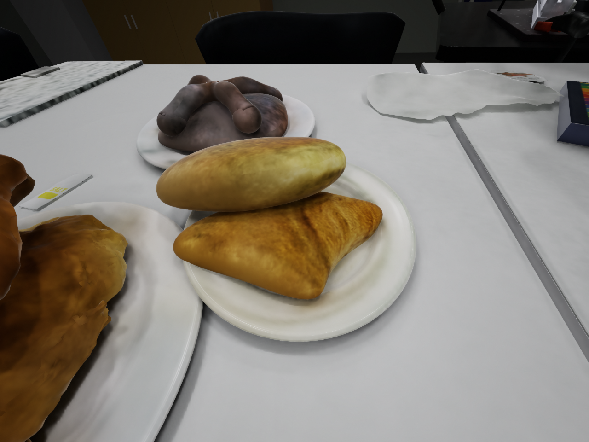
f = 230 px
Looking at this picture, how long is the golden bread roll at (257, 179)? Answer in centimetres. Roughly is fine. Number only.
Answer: 11
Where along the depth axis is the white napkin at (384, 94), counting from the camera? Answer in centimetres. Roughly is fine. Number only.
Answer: 30
